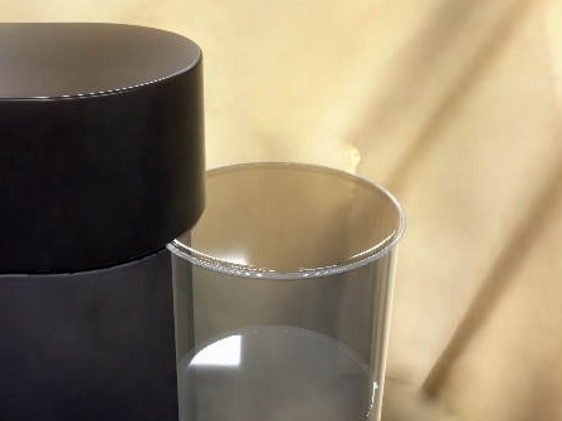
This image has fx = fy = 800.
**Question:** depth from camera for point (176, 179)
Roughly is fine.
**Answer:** 27 centimetres

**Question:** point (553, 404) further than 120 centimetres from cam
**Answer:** no

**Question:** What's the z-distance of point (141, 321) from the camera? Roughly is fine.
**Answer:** 28 centimetres

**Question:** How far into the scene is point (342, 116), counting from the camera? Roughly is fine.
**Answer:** 58 centimetres

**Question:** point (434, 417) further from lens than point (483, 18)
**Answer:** yes

